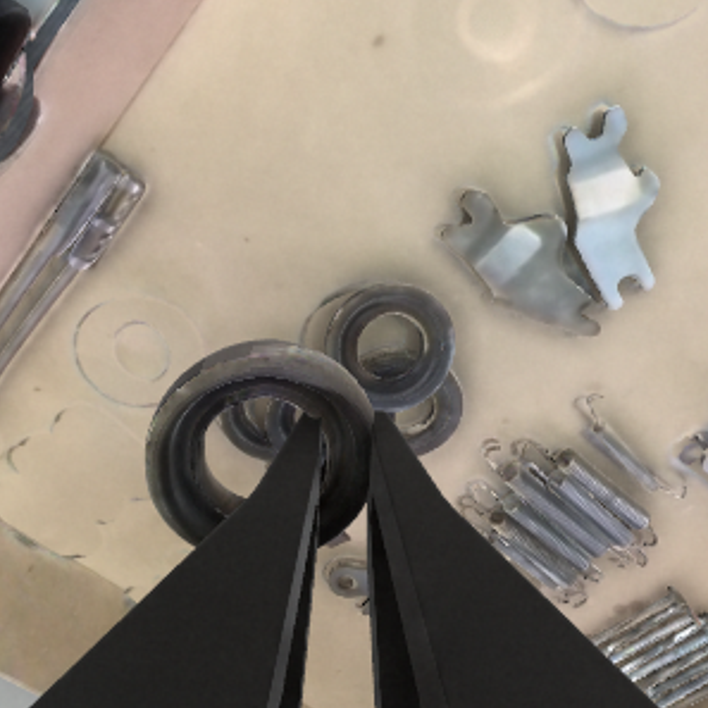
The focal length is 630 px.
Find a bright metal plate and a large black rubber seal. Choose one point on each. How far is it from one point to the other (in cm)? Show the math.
Bright metal plate: pixel (601, 210), depth ≈ 19.9 cm
Large black rubber seal: pixel (170, 482), depth ≈ 11.3 cm
Gap in the image plane ≈ 13.0 cm
Depth gap = 19.9 - 11.3 = 8.6 cm
Distance = √(gap in the image plane² + depth gap²) = √(13.0² + 8.6²) = 15.6 cm
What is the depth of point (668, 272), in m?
0.21
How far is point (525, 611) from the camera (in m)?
0.06
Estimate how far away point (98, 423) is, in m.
0.25
